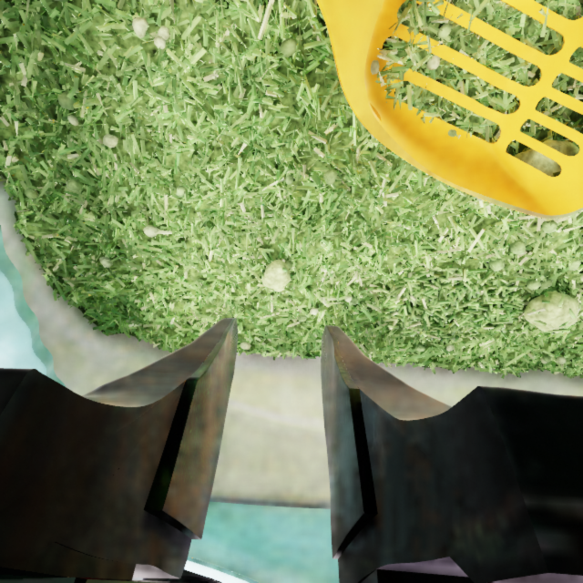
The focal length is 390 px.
From the fingertips, the distance to the yellow-orange litter scoop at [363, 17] comes to 0.097 m.
The remaining forward travel before the fingers are even with the point at [488, 210] is 0.064 m.
Moving straight along its axis, the tool tip reaches the level of the point at [32, 203] after 0.056 m.
Relative to the gripper, the point at [24, 0] is on the left.
